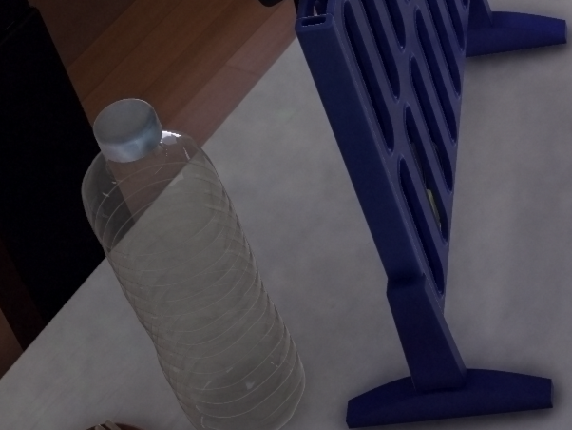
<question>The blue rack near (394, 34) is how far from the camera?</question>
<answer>approximately 107.3cm</answer>
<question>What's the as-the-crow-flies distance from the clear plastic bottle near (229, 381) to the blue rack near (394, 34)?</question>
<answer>approximately 18.4cm</answer>
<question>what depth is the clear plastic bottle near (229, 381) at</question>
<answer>approximately 111.0cm</answer>
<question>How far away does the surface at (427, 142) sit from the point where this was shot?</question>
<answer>approximately 111.2cm</answer>
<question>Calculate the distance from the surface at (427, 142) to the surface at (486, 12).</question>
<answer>approximately 19.0cm</answer>
